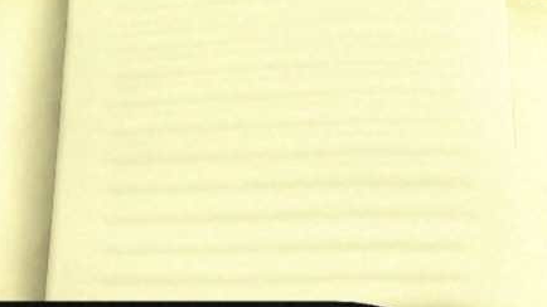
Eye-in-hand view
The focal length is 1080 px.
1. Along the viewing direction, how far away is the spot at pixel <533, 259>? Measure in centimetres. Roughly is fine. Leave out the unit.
22
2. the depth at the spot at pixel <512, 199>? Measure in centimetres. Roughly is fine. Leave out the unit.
16
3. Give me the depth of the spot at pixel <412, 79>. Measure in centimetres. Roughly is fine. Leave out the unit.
17
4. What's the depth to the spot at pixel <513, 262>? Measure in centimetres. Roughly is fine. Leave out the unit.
16
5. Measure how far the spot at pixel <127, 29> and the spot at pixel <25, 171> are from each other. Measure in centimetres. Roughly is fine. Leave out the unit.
4
